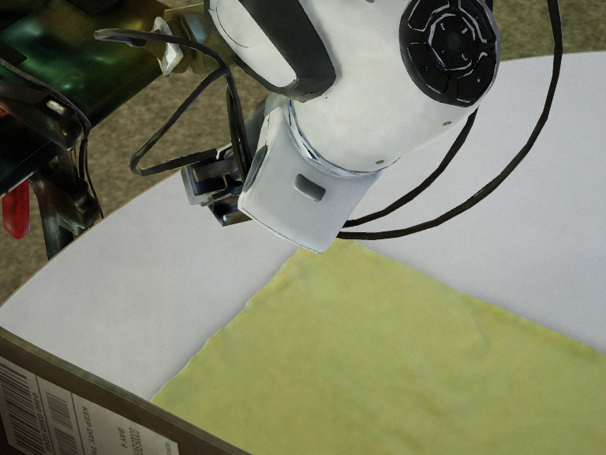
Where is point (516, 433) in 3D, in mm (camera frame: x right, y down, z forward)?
(162, 156, 1173)

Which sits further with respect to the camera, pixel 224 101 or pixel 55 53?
pixel 224 101

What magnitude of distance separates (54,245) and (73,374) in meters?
0.562

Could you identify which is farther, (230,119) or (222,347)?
(222,347)

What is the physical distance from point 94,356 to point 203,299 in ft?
0.340

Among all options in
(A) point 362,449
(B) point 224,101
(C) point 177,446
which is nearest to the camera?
(C) point 177,446

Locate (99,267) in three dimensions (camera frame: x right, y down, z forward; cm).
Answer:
(-17.4, 3.4, 131.5)

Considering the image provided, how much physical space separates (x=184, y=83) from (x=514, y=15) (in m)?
0.584

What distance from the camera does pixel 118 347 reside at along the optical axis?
1253 millimetres

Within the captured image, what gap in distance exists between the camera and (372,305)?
4.159 ft

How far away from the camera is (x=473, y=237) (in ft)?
4.345

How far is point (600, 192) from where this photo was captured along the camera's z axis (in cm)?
135.7

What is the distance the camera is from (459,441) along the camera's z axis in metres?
1.171

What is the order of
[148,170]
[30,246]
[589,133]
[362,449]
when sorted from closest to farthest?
[148,170], [362,449], [589,133], [30,246]

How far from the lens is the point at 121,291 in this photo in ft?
4.248

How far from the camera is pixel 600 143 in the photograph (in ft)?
4.593

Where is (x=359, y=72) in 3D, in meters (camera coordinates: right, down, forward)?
(0.032, -0.087, 0.867)

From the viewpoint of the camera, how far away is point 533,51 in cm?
259.4

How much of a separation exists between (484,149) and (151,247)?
1.036 ft

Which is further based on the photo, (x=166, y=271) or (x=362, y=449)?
(x=166, y=271)

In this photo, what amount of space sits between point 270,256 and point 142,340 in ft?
0.448

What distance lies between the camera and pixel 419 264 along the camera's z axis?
130.5 cm

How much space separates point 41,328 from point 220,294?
15.0 centimetres
